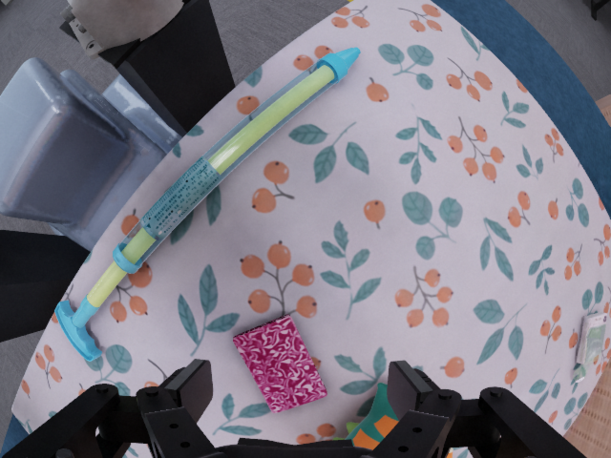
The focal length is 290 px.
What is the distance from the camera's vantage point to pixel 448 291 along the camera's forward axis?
26.3 cm

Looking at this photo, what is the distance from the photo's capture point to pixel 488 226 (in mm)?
270

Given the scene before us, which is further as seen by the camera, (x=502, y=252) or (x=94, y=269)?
(x=502, y=252)

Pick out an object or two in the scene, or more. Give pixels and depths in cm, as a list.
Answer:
- pink patterned card [264, 349]: 24.1 cm

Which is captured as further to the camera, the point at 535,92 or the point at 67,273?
the point at 67,273

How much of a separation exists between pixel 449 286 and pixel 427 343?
6.2 centimetres

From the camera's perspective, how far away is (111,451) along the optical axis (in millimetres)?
61

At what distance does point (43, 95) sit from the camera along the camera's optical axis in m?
0.246

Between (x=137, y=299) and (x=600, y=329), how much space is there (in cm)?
61.9

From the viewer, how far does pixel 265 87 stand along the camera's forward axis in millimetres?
269

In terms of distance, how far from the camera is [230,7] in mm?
1076

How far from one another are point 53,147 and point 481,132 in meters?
0.549

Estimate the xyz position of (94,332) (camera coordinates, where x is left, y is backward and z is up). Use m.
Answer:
(0.227, -0.240, -0.112)

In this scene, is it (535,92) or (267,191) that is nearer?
(267,191)

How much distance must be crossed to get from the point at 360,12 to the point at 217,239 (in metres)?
0.317

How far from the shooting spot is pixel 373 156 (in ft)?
0.881

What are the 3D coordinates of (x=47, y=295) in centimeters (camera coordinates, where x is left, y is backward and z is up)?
(46.4, -36.2, -11.9)

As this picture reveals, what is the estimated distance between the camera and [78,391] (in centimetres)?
23.1
